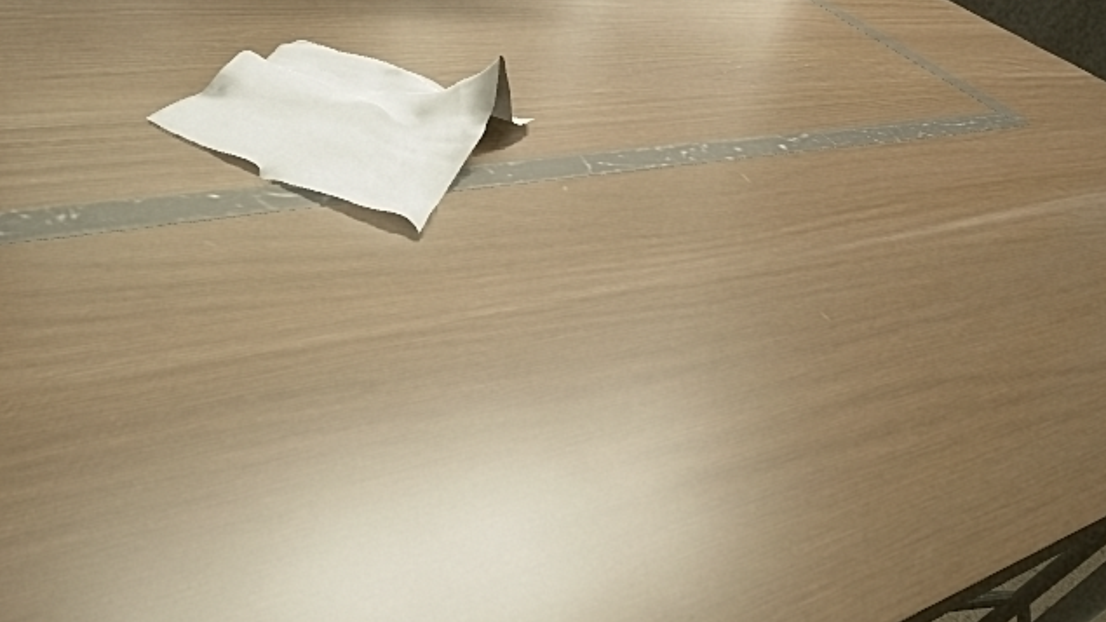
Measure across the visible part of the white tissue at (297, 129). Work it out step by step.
Actual span ≈ 15.8 cm
Endpoints: (148, 118), (475, 144)
Span in pixels = √((475 - 148)² + (144 - 118)²) = 328 px
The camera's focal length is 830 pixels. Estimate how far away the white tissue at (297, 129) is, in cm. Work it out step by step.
Distance = focal length × actual span / span in pixels = 830 × 15.8 / 328 = 40.0 cm
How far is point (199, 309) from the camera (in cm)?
30.7
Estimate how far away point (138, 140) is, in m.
0.382
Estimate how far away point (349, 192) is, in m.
0.379
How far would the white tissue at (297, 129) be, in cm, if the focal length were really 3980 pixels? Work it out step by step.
Distance = focal length × actual span / span in pixels = 3980 × 15.8 / 328 = 191.7 cm
